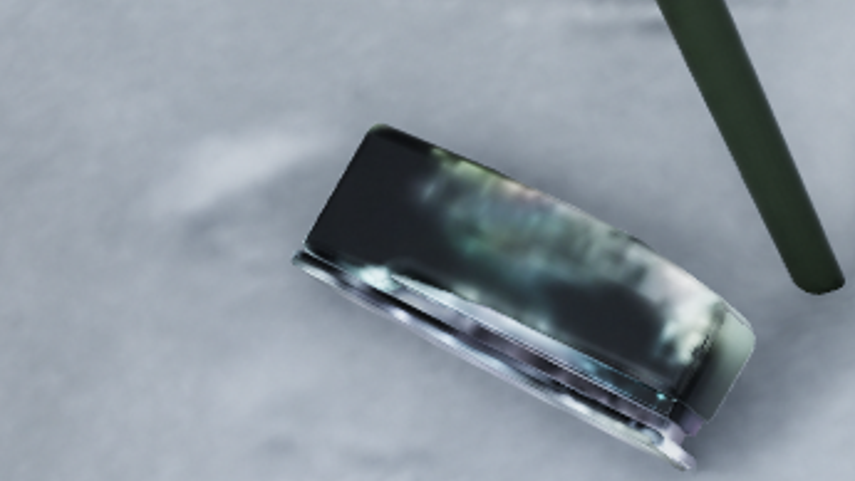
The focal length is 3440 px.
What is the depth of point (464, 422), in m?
1.141
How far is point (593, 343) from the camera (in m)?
1.097
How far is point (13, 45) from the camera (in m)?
1.277
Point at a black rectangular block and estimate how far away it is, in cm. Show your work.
Location: (464, 293)
Edge pixels: (487, 371), (572, 205)
Size in pixels = sqrt((572 - 487)^2 + (371 - 205)^2) = 186 px
Real size: about 6.0 cm
Distance = focal length * real size / size in pixels = 3440 * 6.0 / 186 = 111.0 cm
